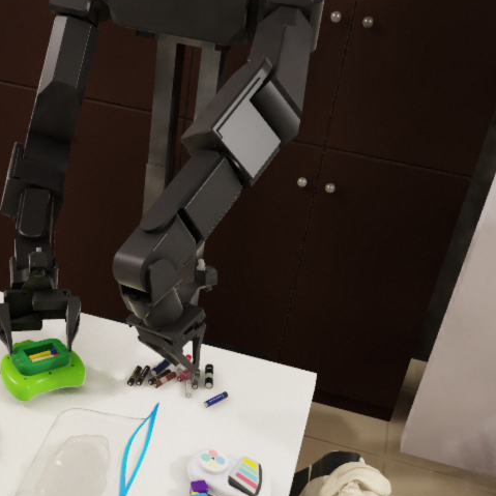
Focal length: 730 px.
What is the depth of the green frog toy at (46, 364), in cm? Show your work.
True span ~ 12.0 cm
Edges: (1, 378), (78, 355)
Apparent span = sqrt((78 - 1)**2 + (378 - 355)**2) = 80 px
Depth = focal length * true span / apparent span = 730 * 12.0 / 80 = 109.5 cm
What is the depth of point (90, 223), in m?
2.333
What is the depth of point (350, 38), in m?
1.855
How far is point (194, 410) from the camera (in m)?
1.108
